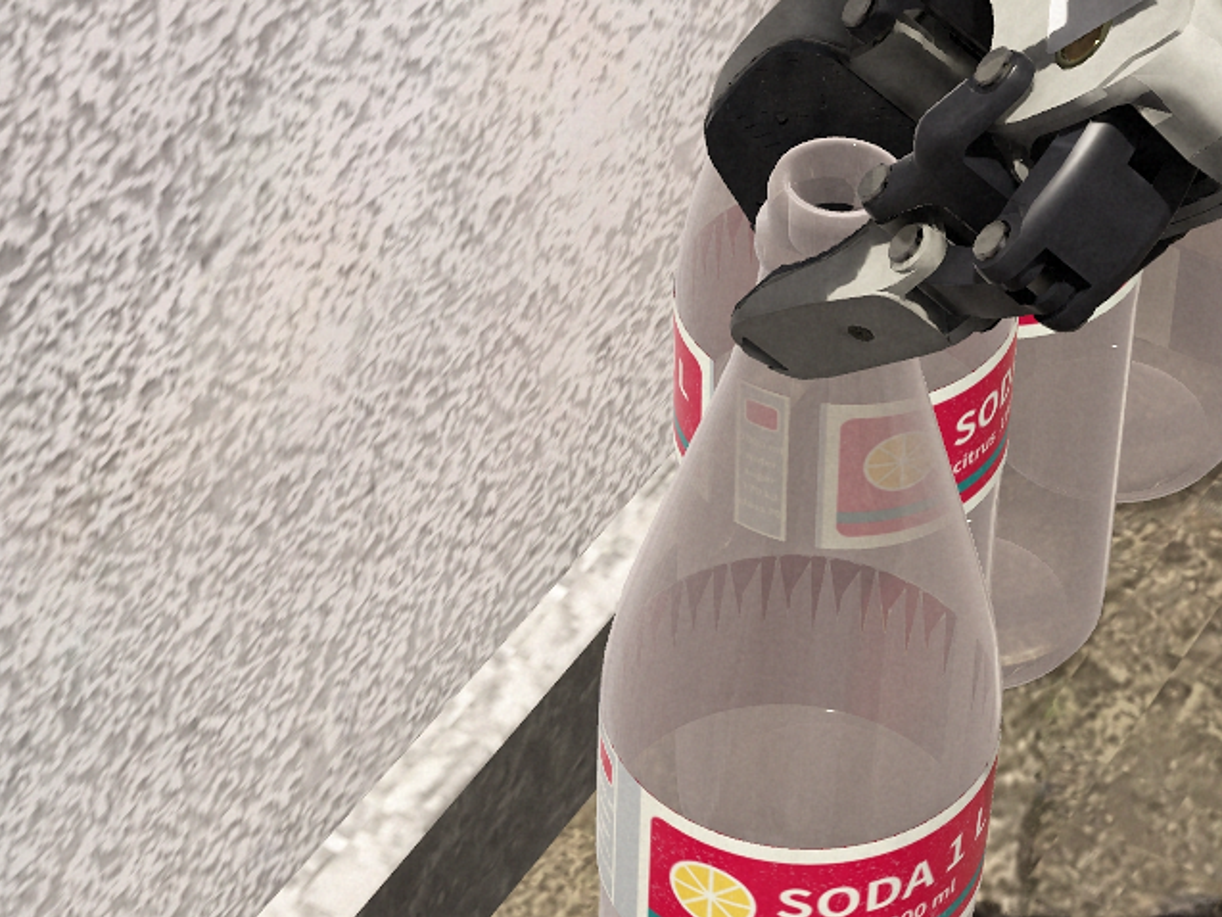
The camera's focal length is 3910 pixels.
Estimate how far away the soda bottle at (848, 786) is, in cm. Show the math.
Physical size ≈ 8.2 cm
Endpoints: (596, 784), (993, 788)
Size in the image = √((993 - 596)² + (788 - 784)²) = 397 px
Distance from the camera = focal length × physical size / size in the image = 3910 × 8.2 / 397 = 80.8 cm
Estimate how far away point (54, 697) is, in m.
0.836
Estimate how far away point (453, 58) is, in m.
0.886
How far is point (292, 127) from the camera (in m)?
0.834
